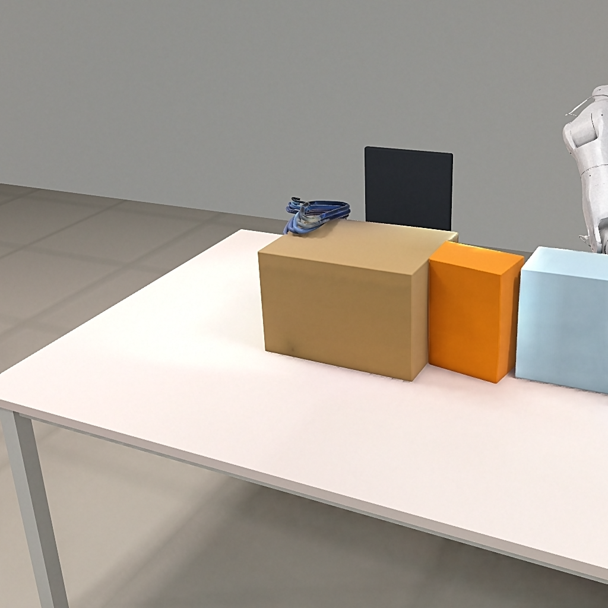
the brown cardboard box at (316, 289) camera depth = 7 ft
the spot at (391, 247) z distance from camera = 7 ft
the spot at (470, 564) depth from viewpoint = 8 ft
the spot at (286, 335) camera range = 7 ft
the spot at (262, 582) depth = 8 ft
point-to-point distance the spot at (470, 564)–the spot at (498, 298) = 3 ft
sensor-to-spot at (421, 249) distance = 7 ft
